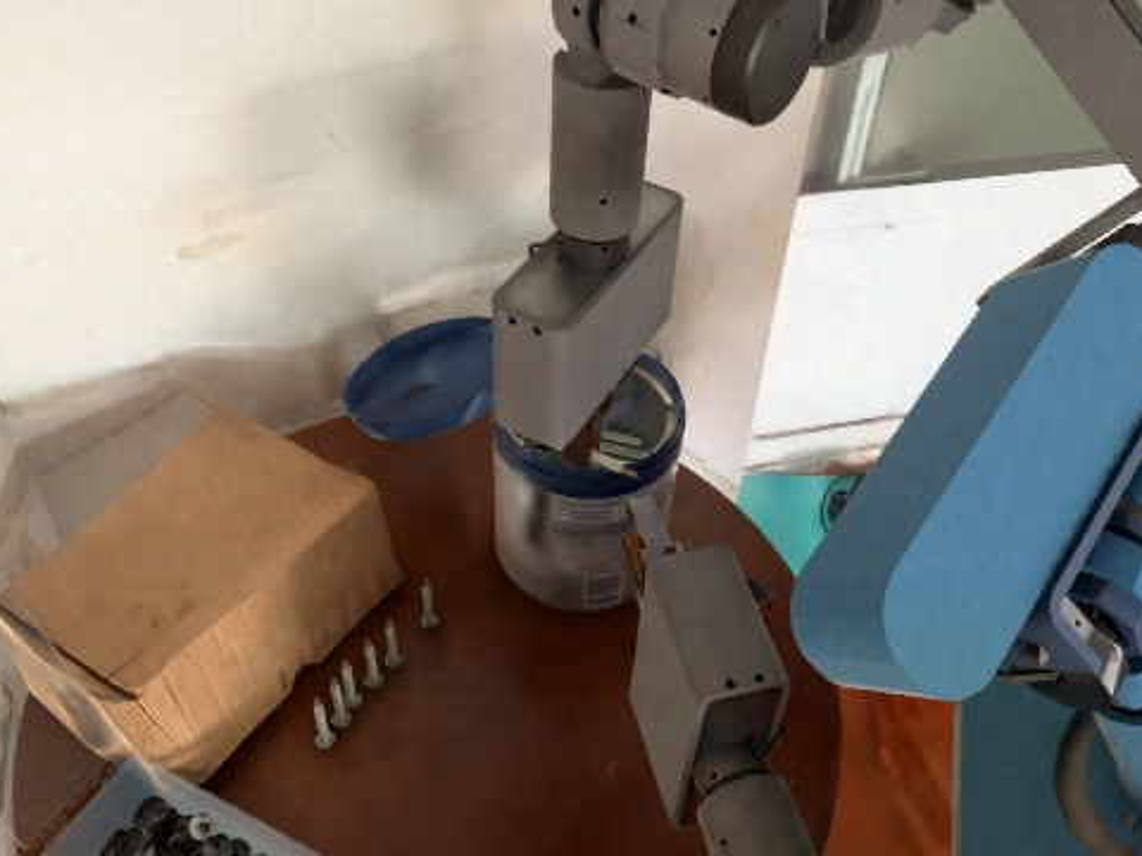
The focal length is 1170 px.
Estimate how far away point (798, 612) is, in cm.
32.4
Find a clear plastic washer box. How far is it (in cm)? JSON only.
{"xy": [17, 735], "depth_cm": 64.9}
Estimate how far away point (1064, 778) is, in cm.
44.1
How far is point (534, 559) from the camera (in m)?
0.847
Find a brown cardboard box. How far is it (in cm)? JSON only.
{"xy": [146, 617], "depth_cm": 72.3}
